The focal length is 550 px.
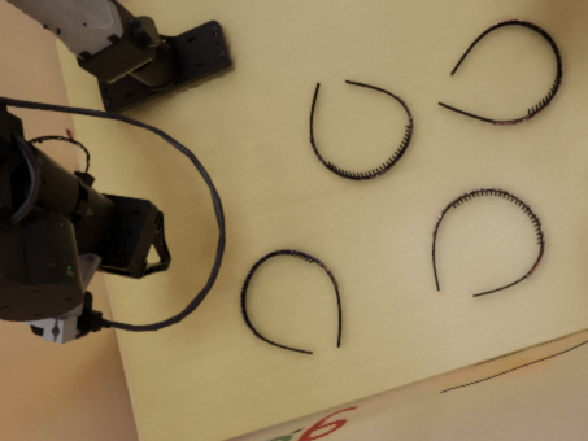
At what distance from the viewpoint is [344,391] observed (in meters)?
0.692

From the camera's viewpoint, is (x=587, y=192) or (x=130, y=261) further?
(x=587, y=192)

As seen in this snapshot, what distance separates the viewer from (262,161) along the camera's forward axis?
2.537 ft

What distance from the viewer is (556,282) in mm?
620

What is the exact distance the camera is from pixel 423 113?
703 mm

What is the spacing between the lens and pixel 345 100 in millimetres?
743

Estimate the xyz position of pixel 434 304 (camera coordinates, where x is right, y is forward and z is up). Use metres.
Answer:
(0.175, 0.667, -0.104)

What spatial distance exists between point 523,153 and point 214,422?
53.2 cm

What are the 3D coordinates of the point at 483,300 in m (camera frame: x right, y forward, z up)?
(0.231, 0.647, -0.098)

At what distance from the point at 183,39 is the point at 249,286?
35.8 cm

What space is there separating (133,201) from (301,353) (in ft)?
1.036

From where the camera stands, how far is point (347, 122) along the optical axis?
29.07 inches

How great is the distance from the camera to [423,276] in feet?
2.218

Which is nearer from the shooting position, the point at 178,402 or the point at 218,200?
the point at 218,200

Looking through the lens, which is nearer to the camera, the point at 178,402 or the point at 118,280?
the point at 178,402

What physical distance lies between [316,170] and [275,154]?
6.3 centimetres

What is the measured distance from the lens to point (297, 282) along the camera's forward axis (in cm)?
73.3

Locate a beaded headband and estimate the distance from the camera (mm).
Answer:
(522, 22), 665 mm
